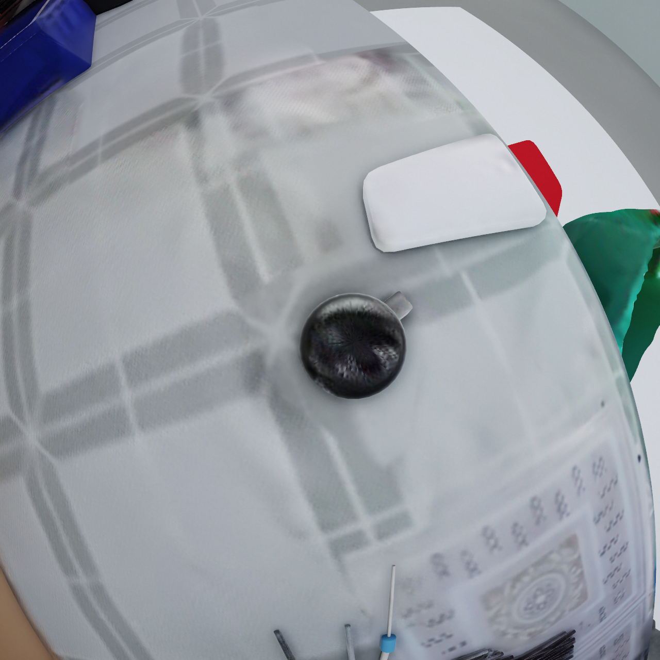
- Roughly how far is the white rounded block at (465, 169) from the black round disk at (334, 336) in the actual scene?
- 16cm.
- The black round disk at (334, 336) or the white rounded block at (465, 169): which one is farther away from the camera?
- The white rounded block.
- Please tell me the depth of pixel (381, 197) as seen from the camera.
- 21cm.
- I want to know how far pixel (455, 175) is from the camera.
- 21cm.
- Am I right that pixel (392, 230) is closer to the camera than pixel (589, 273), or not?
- Yes.
